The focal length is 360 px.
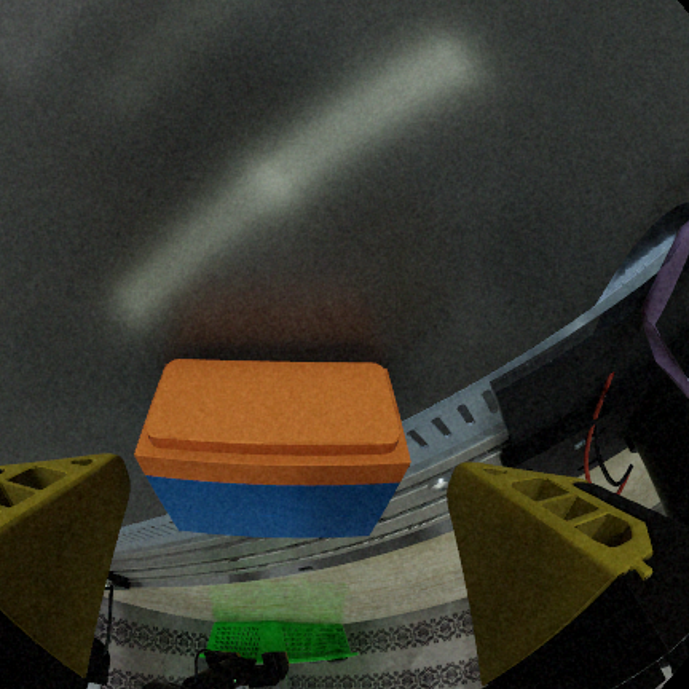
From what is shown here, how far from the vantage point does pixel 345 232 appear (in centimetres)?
7.6

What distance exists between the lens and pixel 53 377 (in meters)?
0.09

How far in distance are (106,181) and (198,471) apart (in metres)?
0.07

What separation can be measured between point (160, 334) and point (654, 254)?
0.17m

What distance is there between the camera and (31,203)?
0.05 metres

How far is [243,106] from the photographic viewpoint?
0.05m

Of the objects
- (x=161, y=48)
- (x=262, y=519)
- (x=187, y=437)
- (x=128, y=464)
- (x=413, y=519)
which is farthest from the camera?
(x=413, y=519)

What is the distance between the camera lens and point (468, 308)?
0.10 m

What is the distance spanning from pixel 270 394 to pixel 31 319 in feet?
0.24

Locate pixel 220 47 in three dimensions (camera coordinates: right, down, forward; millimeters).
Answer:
(-19, -53, 45)

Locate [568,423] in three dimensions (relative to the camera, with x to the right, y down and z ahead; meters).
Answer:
(0.099, 0.034, 0.134)

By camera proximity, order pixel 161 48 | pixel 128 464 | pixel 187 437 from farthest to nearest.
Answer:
1. pixel 128 464
2. pixel 187 437
3. pixel 161 48

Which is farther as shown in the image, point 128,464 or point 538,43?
point 128,464

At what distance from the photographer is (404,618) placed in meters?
0.76

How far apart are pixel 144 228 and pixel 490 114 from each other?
0.260 ft

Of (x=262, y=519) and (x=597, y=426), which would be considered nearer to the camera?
(x=262, y=519)

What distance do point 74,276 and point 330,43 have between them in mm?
79

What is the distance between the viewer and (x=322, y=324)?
0.09m

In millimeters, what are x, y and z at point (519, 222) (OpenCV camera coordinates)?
(45, -30, 80)

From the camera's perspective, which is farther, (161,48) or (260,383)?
(260,383)

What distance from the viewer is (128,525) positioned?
0.589ft

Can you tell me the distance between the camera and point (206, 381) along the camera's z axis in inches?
3.29

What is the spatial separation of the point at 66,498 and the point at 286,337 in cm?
6.7
